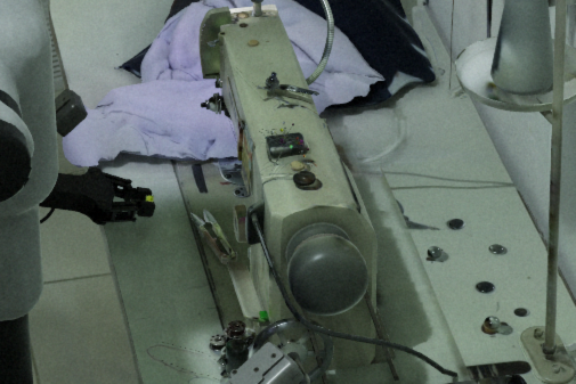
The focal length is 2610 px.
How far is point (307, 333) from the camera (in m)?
2.844
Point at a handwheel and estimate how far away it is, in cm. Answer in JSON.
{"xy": [337, 269], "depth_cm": 275.1}
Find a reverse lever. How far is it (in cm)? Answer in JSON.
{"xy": [252, 305], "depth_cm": 288.3}
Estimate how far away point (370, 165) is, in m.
3.265
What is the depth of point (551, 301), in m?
2.885
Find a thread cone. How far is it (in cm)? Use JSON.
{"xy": [522, 18], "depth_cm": 278.4}
